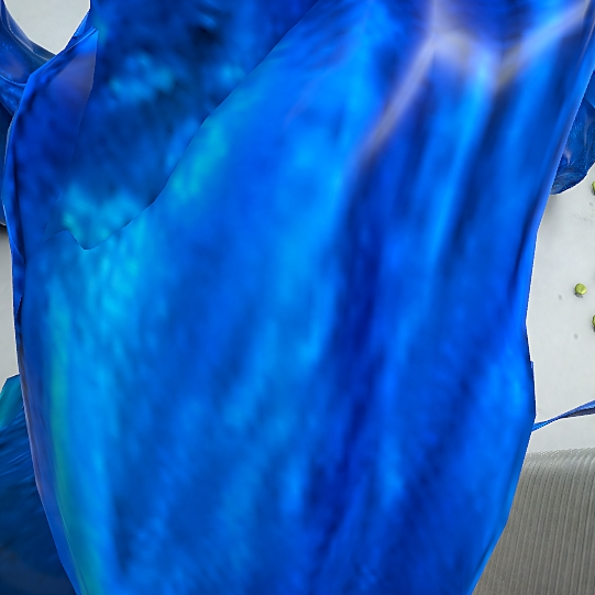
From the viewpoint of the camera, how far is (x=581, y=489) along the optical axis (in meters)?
0.339

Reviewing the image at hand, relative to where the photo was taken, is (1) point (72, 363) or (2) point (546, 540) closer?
(1) point (72, 363)

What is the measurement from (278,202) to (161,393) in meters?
0.020

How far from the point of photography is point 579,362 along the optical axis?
0.549 metres

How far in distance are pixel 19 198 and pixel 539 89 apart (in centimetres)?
5.1

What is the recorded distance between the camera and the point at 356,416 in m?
0.049

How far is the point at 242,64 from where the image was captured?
0.158 feet

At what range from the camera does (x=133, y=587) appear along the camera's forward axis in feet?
0.153

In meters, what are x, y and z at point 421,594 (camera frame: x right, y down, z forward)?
(0.014, 0.034, 0.058)

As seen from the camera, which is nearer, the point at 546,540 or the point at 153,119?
the point at 153,119

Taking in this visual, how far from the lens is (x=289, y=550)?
48mm

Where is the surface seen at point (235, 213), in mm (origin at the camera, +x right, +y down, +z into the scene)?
(-5, -7, 42)

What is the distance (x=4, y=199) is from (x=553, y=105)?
0.176ft

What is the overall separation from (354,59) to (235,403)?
3.0 cm

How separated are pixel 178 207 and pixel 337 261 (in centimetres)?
1.6

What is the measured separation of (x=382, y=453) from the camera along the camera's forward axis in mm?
53

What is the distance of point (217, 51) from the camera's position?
4.7 cm

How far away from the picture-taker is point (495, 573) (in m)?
0.371

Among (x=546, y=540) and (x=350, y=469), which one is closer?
(x=350, y=469)

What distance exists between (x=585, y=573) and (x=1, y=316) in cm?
45.3

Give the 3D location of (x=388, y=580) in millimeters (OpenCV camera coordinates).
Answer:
(10, 32, 59)
